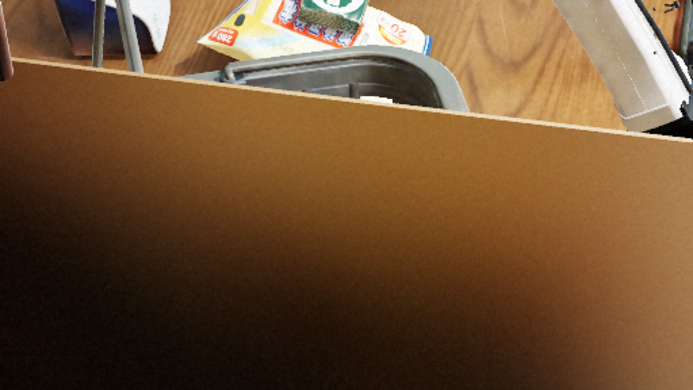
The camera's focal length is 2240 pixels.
Depth reading at point (x=275, y=29)? Roughly is fine. Spell it out. two hundred seventeen centimetres
Check whether the distance from the camera to point (x=468, y=291) exceeds 300 centimetres. Write 1 for yes and 0 for no. 0
What's the 3D distance point (x=390, y=329) to point (x=468, y=291)? Roughly is fine. Spell it out. six centimetres
Which one's nearer, point (x=374, y=148) or point (x=33, y=53)? point (x=374, y=148)
I want the one farther from the camera, point (x=390, y=329) or point (x=53, y=8). point (x=53, y=8)
